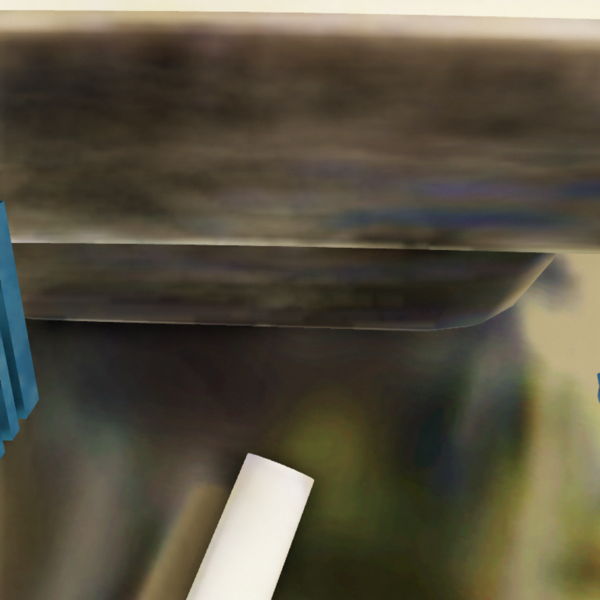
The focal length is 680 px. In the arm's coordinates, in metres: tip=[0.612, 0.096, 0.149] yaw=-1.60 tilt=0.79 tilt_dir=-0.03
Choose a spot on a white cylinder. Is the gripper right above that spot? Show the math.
White cylinder: pixel (257, 544)
Spot straight below the gripper: (303, 433)
Gap right in the picture ≈ -0.008 m
Gap up in the picture ≈ -0.023 m
Picture right, in the arm's axes = (cos(yaw), sin(yaw)) = (cos(-1.60), sin(-1.60)) = (-0.029, -1.000)
Picture up, in the arm's axes = (-sin(yaw), cos(yaw)) = (1.000, -0.029)
Move = gap right × picture right + gap up × picture up = -0.008 × (-0.029, -1.000) + (-0.023) × (1.000, -0.029) = (-0.023, 0.009) m
New position = tip + move = (0.612, 0.096) + (-0.023, 0.009) = (0.589, 0.105) m
Distance to move = √((-0.023)² + 0.009²) = 0.025 m
Lined up (within 0.02 m)? 0.025 ≥ 0.02, so no
